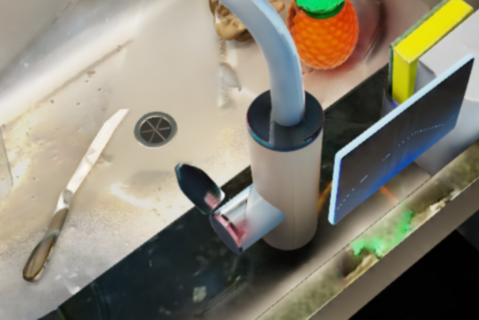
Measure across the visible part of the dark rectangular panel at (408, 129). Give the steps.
Physical size ≈ 12.0 cm
Edge pixels: (330, 192), (468, 82)
Size in pixels = sqrt((468 - 330)^2 + (192 - 82)^2) = 176 px
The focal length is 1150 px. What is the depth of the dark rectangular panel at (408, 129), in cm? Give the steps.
Depth = focal length * physical size / size in pixels = 1150 * 12.0 / 176 = 78.4 cm
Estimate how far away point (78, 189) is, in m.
1.177
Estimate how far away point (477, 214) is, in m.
1.787
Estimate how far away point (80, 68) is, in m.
1.252
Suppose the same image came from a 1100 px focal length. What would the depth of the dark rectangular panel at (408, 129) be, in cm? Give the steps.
Depth = focal length * physical size / size in pixels = 1100 * 12.0 / 176 = 75.0 cm
